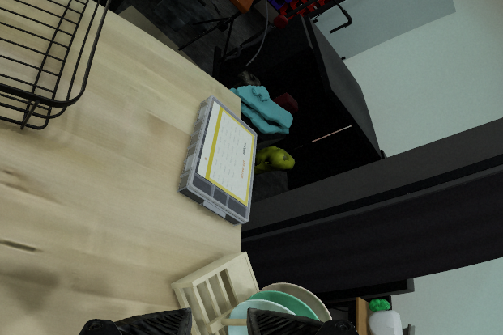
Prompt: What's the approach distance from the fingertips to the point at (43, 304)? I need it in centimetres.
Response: About 7.8 cm.

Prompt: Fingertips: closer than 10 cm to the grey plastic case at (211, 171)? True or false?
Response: False.

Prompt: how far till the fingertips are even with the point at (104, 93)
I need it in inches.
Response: About 10.3 in.

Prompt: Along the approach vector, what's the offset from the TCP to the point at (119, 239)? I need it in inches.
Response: About 7.0 in.

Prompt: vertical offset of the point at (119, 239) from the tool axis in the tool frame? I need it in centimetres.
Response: 3.1 cm down.

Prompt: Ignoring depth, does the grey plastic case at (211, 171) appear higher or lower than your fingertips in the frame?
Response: Higher.

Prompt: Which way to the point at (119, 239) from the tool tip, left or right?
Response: Left.

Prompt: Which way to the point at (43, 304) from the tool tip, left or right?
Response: Left.

